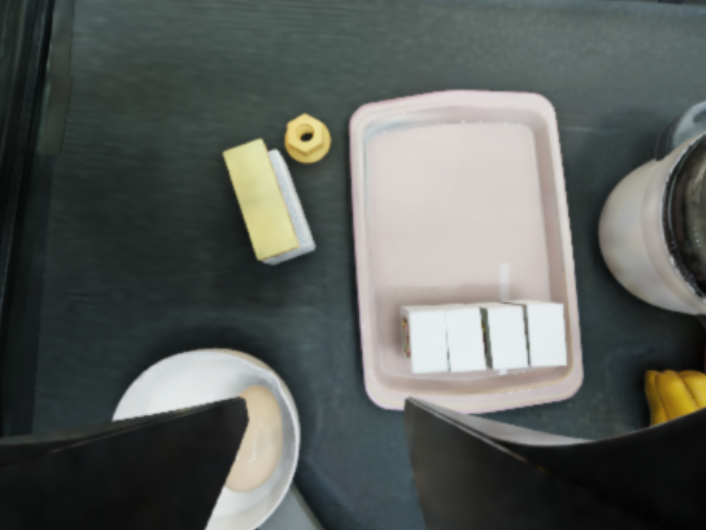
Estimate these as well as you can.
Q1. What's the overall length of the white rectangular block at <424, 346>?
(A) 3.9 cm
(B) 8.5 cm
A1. A

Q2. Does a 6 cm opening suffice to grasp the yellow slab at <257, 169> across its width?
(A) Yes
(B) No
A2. A

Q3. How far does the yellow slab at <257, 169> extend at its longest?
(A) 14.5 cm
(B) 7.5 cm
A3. B

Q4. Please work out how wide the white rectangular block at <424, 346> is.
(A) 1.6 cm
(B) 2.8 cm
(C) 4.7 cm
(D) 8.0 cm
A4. B

